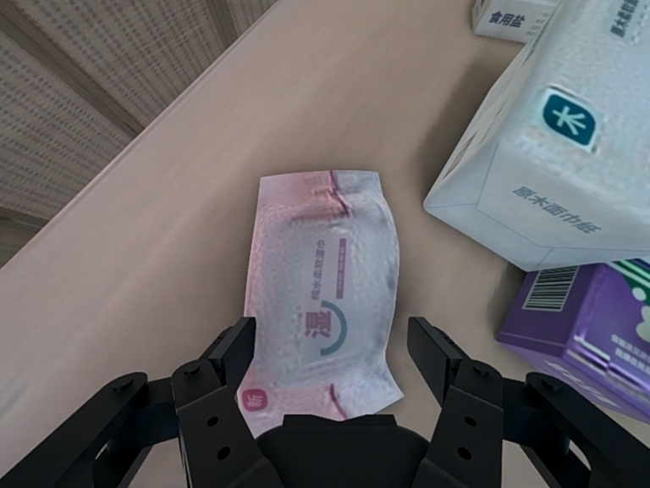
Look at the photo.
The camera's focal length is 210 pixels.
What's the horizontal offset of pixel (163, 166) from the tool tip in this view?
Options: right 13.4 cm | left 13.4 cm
left 13.4 cm
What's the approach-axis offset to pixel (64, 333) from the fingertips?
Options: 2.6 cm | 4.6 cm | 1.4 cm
1.4 cm
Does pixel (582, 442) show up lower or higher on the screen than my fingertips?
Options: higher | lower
lower
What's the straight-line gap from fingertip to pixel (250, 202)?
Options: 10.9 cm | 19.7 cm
10.9 cm
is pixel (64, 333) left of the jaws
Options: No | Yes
Yes
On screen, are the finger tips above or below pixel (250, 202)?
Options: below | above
below
